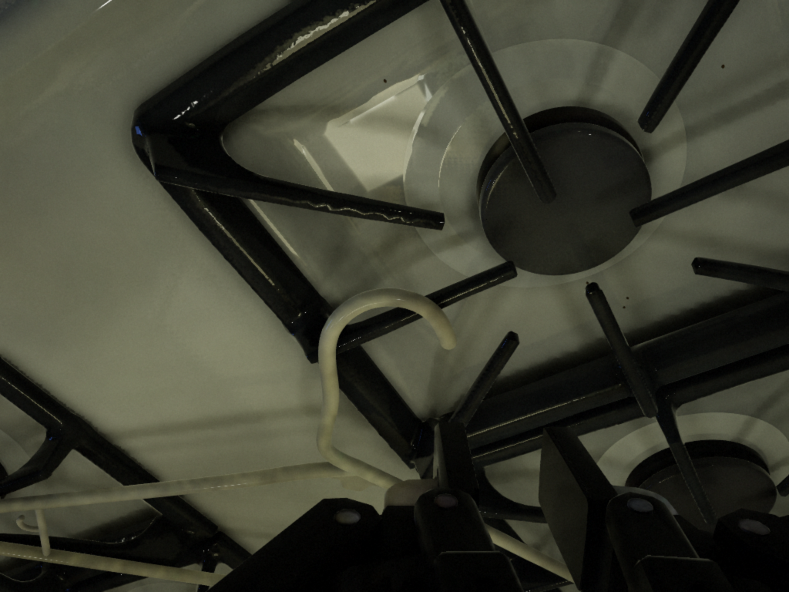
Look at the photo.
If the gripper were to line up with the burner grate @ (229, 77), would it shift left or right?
Left, judging by the image.
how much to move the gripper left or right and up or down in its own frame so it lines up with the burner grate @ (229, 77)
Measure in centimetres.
The gripper should go 8.5 cm left and 10.3 cm up.
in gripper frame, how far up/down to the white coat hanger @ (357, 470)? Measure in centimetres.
Shift 7.1 cm down.
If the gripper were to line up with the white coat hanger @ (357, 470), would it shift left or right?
Left, judging by the image.
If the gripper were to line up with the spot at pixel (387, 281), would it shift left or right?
Left, judging by the image.
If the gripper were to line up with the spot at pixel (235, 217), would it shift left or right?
Left, judging by the image.
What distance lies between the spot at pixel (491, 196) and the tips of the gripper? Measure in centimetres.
12.3 cm in a straight line.
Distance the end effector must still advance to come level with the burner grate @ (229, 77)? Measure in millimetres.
Looks like 83 mm.
